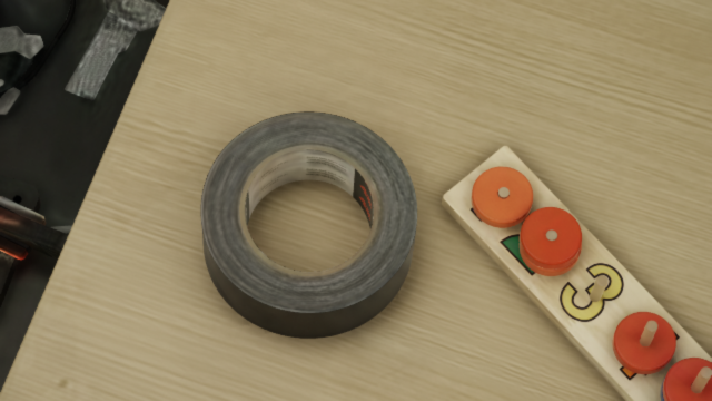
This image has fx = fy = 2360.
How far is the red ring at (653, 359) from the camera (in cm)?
138.0
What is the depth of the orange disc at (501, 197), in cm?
144.6
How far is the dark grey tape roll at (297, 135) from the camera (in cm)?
140.4
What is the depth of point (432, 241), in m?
1.431
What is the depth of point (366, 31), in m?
1.481
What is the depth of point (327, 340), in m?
1.406
